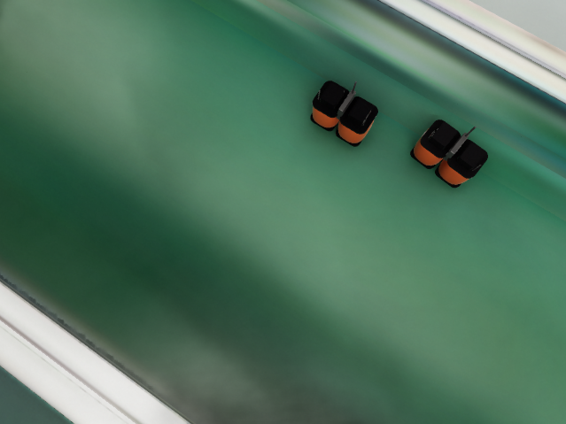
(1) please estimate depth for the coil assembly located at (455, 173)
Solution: 33 cm
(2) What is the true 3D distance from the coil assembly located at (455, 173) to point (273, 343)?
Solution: 21 cm
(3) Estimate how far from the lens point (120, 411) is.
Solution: 31 cm
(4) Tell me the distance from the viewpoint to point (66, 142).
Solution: 37 cm
